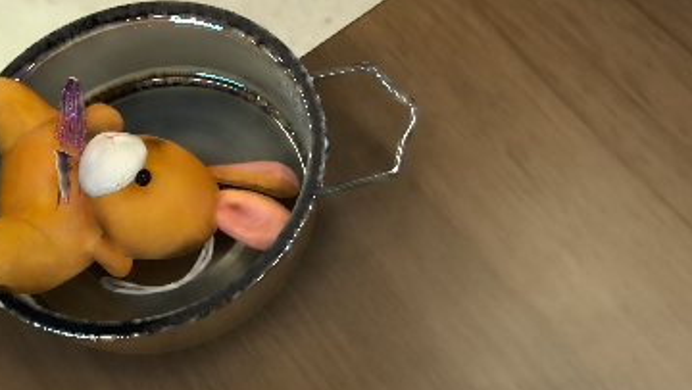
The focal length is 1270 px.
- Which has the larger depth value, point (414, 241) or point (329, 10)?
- Point (329, 10) is farther.
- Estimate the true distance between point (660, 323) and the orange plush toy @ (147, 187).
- I'd say 0.133 m.
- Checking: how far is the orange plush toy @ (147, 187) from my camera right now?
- 0.321 m, roughly.
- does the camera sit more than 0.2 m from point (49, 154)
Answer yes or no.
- Yes.
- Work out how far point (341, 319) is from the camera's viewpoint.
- It's roughly 0.330 m from the lens.
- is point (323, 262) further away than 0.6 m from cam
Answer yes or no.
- No.
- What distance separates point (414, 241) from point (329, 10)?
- About 0.930 m.
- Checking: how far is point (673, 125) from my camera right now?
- About 0.344 m.
